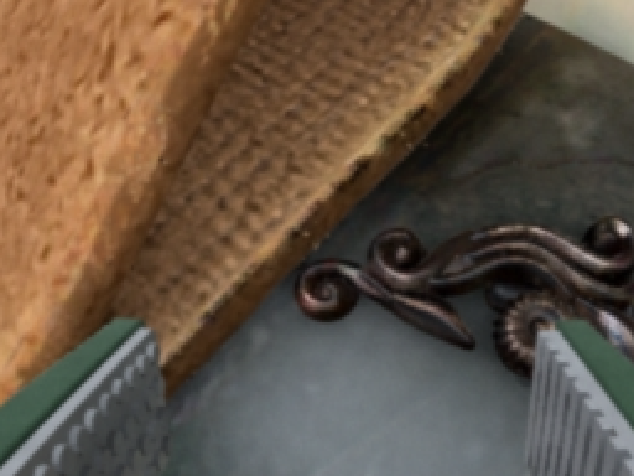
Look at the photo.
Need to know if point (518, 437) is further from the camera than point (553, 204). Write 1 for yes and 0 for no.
0
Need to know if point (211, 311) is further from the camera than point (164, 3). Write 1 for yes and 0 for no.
1
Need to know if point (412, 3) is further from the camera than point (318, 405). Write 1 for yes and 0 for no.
1
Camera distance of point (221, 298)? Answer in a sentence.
It's 7.9 inches away.
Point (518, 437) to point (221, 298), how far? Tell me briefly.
Estimated: 4.3 inches.
